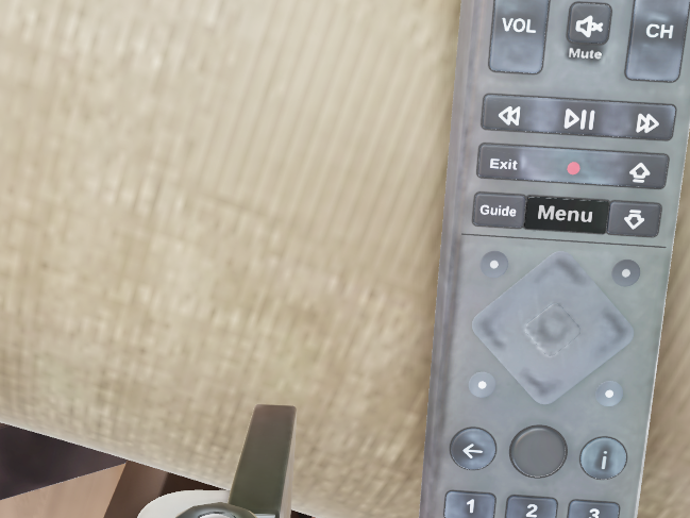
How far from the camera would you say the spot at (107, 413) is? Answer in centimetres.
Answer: ~23.6 cm
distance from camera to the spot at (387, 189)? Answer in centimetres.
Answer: ~19.7 cm
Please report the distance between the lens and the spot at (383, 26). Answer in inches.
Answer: ~7.4 in
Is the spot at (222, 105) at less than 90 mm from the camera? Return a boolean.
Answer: false
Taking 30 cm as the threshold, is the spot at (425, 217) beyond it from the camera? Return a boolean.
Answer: false
